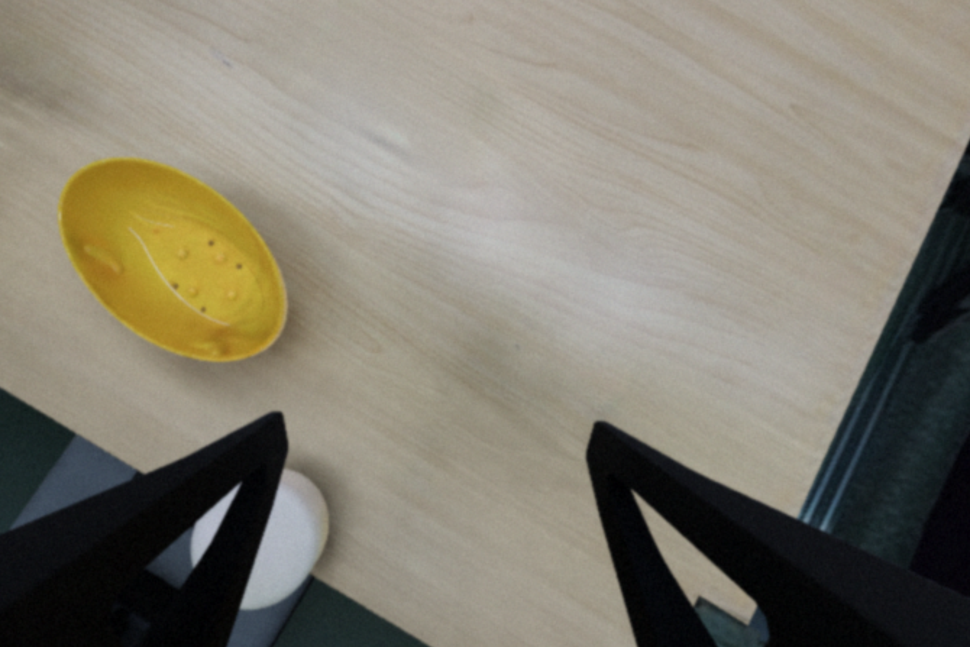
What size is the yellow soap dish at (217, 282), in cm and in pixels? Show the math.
Real size ≈ 12.5 cm
Edge pixels: (81, 168), (263, 350)
Apparent size = sqrt((263 - 81)^2 + (350 - 168)^2) = 257 px
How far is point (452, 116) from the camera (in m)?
0.265
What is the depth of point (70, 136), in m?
0.253
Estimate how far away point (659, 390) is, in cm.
25.3
